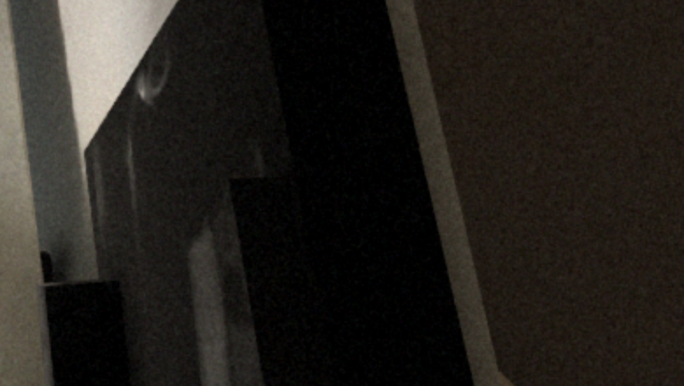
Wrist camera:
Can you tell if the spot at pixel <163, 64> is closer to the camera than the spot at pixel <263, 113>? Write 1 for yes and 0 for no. 0
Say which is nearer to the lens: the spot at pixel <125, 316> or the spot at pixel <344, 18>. the spot at pixel <344, 18>
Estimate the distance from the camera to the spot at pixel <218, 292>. about 15.4cm
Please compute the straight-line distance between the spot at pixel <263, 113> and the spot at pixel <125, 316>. about 8.0cm
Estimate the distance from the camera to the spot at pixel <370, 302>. about 14.8cm
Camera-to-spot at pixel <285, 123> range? about 15.2cm
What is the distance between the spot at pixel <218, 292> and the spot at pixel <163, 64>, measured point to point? about 5.6cm
